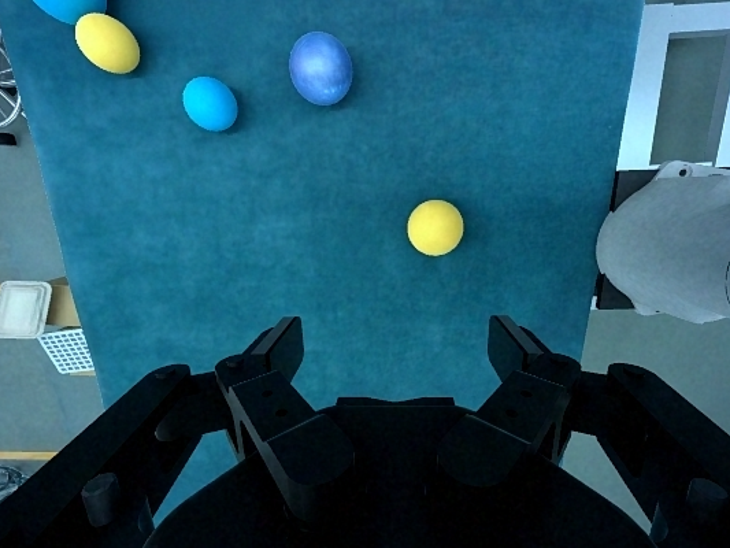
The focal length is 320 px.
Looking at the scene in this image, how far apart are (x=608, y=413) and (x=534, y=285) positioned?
1.118 feet

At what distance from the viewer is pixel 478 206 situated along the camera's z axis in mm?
372

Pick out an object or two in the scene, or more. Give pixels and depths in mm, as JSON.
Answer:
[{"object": "small blue ball", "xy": [217, 102], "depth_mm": 327}, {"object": "plastic container", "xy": [29, 300], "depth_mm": 932}, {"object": "purple blue shiny ball", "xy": [330, 74], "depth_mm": 301}]

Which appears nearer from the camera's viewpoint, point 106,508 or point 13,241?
point 106,508

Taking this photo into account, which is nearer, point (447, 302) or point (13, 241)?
point (447, 302)

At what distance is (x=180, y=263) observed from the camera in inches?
16.57

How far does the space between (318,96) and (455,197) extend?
18.5 centimetres

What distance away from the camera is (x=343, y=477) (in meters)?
0.052

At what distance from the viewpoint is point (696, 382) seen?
1.153 m

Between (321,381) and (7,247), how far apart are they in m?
1.480

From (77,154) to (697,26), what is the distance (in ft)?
4.346

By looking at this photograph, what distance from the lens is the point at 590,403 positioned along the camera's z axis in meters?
0.087

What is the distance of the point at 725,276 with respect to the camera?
23.6 cm

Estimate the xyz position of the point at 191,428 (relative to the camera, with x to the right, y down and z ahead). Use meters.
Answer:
(-0.052, 0.046, 0.098)

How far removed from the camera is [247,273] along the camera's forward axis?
41.7 cm

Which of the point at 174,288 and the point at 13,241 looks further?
the point at 13,241

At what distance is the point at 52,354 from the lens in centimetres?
100.8

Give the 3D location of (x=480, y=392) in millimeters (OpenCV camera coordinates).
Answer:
(163, 166, 434)
